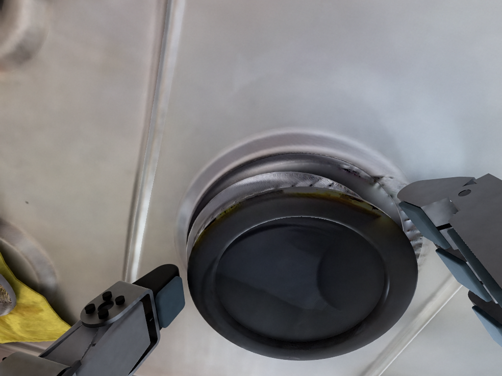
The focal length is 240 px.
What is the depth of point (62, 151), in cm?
15.9
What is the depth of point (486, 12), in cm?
11.1
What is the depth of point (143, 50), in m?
0.13
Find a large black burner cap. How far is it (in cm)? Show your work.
Position in the image: (345, 279)
Edge pixels: (187, 273), (418, 273)
Size in the image = 418 - 187 = 231 px
Real size ≈ 12.7 cm
Depth = focal length × real size / size in the image = 240 × 12.7 / 231 = 13.2 cm
